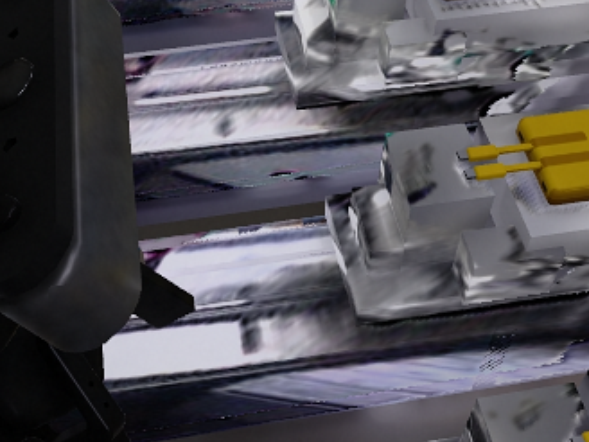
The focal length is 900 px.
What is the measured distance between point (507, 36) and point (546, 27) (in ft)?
0.104

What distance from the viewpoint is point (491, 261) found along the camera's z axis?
1.881ft

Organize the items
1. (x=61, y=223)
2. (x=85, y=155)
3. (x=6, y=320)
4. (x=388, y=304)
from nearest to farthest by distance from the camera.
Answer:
1. (x=61, y=223)
2. (x=85, y=155)
3. (x=6, y=320)
4. (x=388, y=304)

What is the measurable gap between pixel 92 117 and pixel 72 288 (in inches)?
2.01

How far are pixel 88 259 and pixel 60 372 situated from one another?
4.20 inches

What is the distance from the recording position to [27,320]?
0.197m

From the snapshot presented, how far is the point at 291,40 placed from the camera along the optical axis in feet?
2.503

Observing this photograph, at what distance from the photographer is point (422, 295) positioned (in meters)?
0.610

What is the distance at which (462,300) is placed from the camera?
60.6 cm

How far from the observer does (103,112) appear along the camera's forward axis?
0.761ft

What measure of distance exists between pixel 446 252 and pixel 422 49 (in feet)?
0.578

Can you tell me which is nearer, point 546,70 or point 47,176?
point 47,176

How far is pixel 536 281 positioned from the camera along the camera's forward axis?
1.965 feet

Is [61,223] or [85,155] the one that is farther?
[85,155]

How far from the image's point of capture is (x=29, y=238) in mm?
191

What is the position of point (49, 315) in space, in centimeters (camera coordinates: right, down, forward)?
(-5.3, 2.1, 19.5)

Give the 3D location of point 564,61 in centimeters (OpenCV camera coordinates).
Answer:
(22.4, -13.1, 75.8)

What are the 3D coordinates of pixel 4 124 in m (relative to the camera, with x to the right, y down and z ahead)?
(-0.070, -0.023, 0.216)

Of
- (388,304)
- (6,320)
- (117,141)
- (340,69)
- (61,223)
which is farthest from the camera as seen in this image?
(340,69)

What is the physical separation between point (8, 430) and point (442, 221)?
370 mm

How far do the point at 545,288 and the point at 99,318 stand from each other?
45.8cm

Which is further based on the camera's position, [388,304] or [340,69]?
[340,69]

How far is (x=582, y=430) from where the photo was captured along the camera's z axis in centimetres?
47.9
